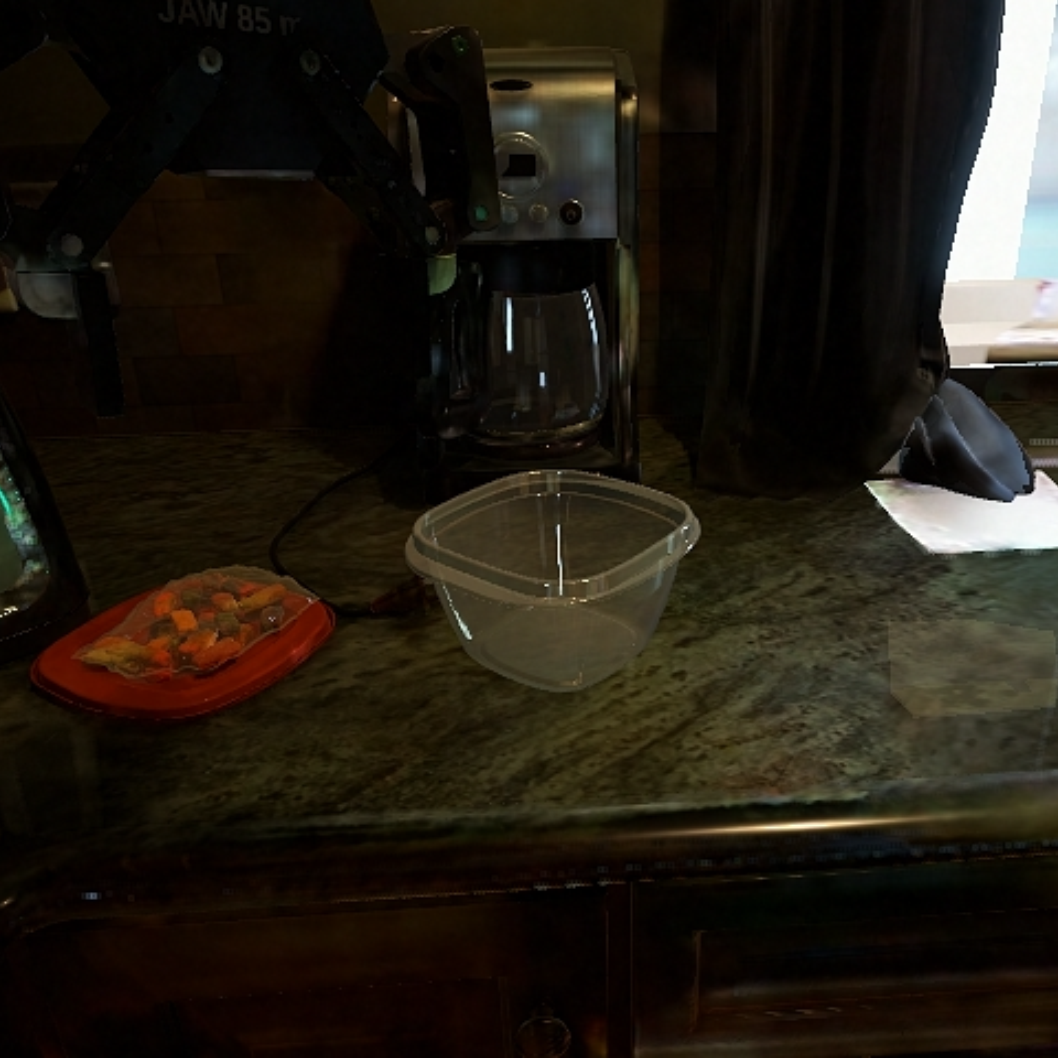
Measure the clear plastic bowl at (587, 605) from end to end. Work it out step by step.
True size ≈ 16.0 cm
Endpoints: (429, 510), (658, 619)
Size in pixels = √((658 − 429)² + (619 − 510)²) = 254 px
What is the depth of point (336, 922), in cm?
51.2
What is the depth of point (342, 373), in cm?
102.8
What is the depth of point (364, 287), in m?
0.994
